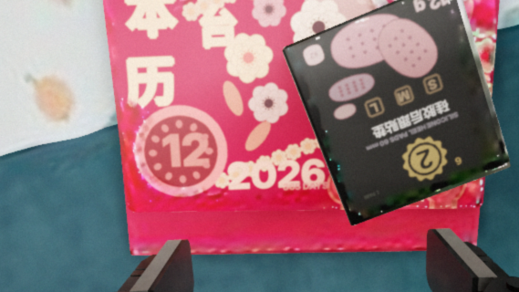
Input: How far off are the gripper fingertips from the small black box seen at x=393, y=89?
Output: 0.076 m away.
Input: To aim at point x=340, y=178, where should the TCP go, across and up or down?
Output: Adjust 0.015 m right and 0.020 m up.
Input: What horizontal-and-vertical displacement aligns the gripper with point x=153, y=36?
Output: About 0.081 m left and 0.085 m up.
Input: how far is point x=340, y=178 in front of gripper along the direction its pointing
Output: It's 0.032 m.
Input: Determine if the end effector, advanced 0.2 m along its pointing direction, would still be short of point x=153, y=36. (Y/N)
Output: N
